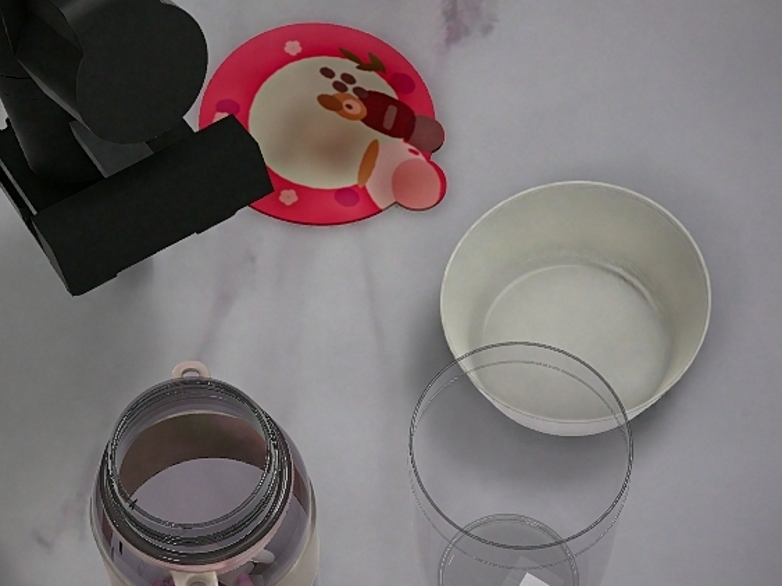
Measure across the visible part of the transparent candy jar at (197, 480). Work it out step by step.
Physical size ≈ 8.0 cm
Opposite edges: (94, 480), (311, 480)
Apparent size = 311 − 94 = 217 px
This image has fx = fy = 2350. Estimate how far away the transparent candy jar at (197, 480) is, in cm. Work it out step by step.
Distance = focal length × physical size / apparent size = 2350 × 8.0 / 217 = 86.6 cm
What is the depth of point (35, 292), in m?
1.099
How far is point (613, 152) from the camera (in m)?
1.112
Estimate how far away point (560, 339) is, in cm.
106.7
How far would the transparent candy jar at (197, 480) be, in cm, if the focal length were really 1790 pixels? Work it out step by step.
Distance = focal length × physical size / apparent size = 1790 × 8.0 / 217 = 66.0 cm
